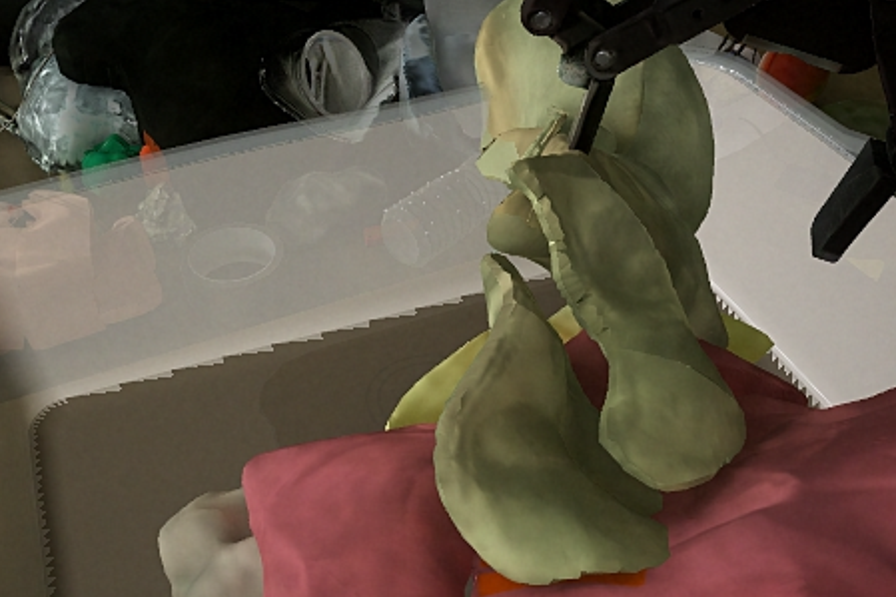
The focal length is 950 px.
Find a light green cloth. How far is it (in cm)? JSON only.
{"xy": [619, 222], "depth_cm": 28.4}
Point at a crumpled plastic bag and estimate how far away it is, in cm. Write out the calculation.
Pixel: (70, 118)
Edges: (18, 126), (125, 94)
Apparent span = sqrt((125 - 18)^2 + (126 - 94)^2) = 112 px
Actual span: about 12.4 cm
Distance from the camera = focal length * actual span / apparent span = 950 * 12.4 / 112 = 105.2 cm
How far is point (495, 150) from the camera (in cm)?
38.7
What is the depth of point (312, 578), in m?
0.25
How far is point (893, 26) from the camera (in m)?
0.25
